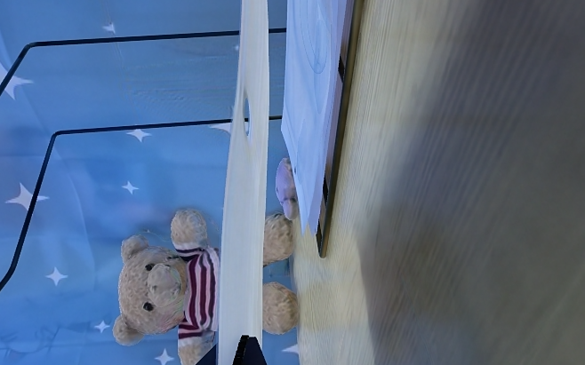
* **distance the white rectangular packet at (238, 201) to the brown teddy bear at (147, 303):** 705mm.
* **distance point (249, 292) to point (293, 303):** 660mm.
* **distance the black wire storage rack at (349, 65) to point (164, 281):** 524mm.
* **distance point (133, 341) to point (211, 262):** 167mm.
